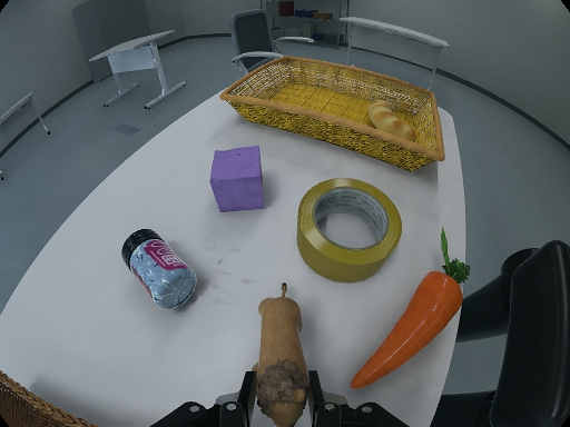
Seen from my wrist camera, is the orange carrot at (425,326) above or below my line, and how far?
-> 1.9 centimeters up
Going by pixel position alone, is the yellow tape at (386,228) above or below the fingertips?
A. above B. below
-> A.
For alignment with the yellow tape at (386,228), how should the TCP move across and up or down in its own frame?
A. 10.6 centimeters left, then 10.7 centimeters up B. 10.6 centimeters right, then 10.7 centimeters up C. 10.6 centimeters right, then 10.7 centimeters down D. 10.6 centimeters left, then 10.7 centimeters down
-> B.
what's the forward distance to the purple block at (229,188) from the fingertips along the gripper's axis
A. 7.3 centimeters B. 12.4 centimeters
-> B.
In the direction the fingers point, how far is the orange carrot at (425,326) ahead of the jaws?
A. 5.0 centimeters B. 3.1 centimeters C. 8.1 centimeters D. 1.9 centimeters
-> B.
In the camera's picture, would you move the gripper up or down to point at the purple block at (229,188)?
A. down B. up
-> B.
